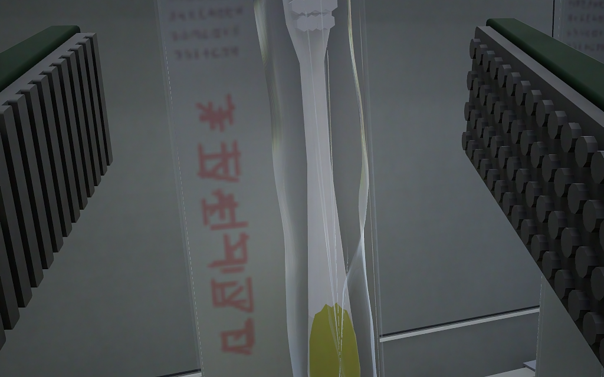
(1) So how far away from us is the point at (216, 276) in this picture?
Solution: Looks like 0.158 metres.
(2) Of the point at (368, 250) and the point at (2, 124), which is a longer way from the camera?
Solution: The point at (368, 250) sits farther back.
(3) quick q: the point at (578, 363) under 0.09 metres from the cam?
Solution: No
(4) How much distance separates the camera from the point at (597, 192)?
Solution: Estimated at 0.069 metres.
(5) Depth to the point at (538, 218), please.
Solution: It's roughly 0.083 metres from the lens.
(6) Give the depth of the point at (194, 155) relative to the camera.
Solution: It's roughly 0.151 metres from the lens.
